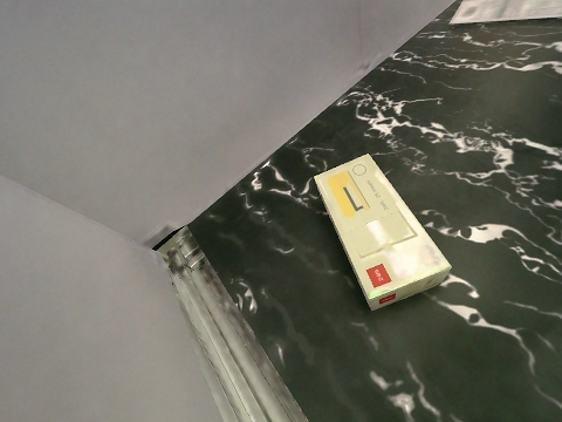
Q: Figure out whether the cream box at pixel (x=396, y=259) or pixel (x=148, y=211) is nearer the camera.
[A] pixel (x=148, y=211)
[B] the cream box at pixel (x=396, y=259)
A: [B] the cream box at pixel (x=396, y=259)
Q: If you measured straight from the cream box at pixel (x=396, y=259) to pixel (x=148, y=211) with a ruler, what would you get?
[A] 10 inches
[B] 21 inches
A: [A] 10 inches
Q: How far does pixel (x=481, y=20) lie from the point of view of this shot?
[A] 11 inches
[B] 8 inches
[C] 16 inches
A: [A] 11 inches
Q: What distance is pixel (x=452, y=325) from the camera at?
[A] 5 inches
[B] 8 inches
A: [A] 5 inches
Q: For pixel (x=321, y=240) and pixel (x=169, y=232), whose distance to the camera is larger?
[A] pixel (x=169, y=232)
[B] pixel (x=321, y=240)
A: [A] pixel (x=169, y=232)
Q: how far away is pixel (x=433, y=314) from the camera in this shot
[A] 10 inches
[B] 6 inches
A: [B] 6 inches
